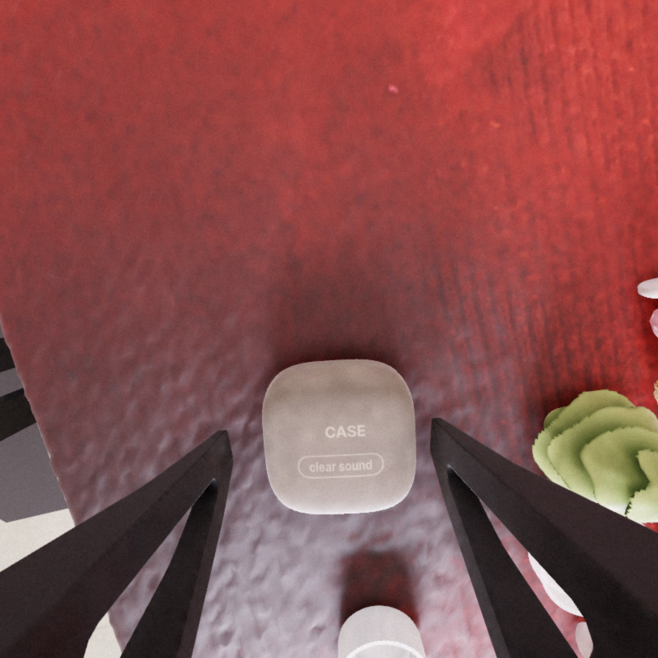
the green swirled ornament located at column 638, row 483 range from camera (cm): 9.2
more distant of the point at column 294, row 462 / the point at column 21, row 488: point at column 21, row 488
z offset the point at column 350, row 636 from the small rounded case located at column 347, row 445 (cm): 3.3
the point at column 473, row 529 distance to camera (cm): 8.8
measured depth of the point at column 601, row 478 (cm): 9.7
foreground pick, the point at column 561, row 462 vs the point at column 178, row 647: point at column 178, row 647
